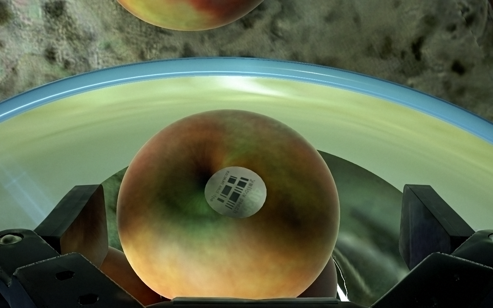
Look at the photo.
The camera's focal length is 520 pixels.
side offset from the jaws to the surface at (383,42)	0.056 m to the right
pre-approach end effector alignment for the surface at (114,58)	0.060 m to the left, 0.036 m up
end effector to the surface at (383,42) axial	0.070 m
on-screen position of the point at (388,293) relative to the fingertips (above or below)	below
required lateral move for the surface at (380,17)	right
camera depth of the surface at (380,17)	0.217 m
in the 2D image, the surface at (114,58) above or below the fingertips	above
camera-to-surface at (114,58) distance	0.231 m
